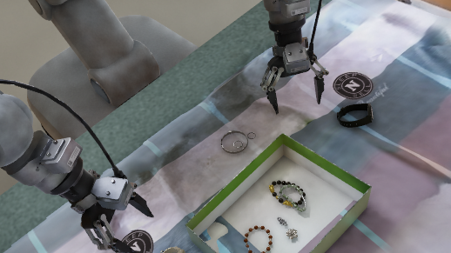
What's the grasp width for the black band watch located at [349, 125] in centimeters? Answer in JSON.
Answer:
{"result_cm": 7}
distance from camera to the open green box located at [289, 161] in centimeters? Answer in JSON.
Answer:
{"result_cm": 94}
